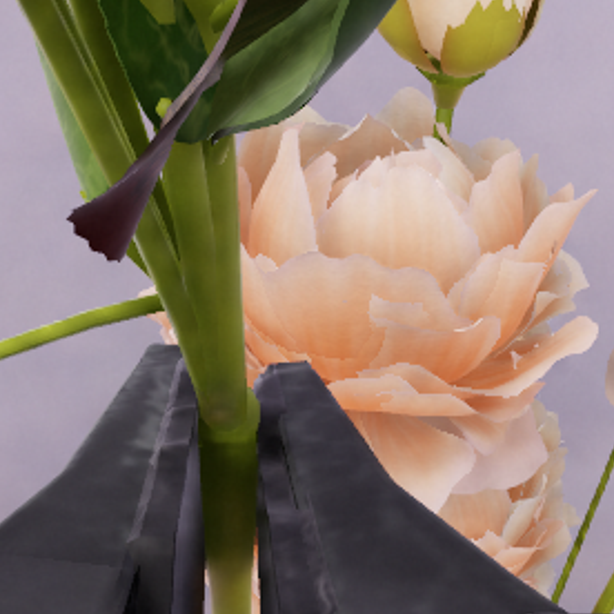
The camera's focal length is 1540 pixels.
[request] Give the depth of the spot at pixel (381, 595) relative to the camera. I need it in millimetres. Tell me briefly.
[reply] Depth: 91mm.
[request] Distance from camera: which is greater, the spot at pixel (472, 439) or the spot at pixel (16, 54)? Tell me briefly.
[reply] I'd go with the spot at pixel (16, 54).
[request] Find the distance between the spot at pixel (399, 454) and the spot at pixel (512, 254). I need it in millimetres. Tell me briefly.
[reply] Roughly 33mm in a straight line.
